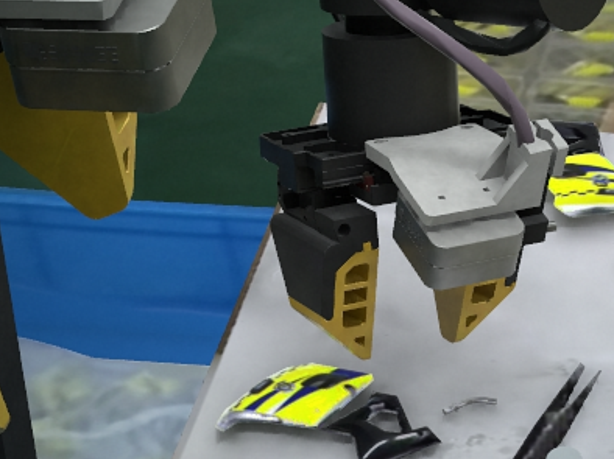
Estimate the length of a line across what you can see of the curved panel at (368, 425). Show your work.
True size ≈ 8.8 cm
Edge pixels: (252, 388), (433, 446)
Apparent size = √((433 - 252)² + (446 - 388)²) = 190 px
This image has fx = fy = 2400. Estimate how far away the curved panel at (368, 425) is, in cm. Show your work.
Distance = focal length · true size / apparent size = 2400 · 8.8 / 190 = 111.2 cm
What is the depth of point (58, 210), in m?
1.942
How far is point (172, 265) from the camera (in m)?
1.961
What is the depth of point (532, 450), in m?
1.059
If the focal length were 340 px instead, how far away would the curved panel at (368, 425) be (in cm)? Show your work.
Distance = focal length · true size / apparent size = 340 · 8.8 / 190 = 15.7 cm
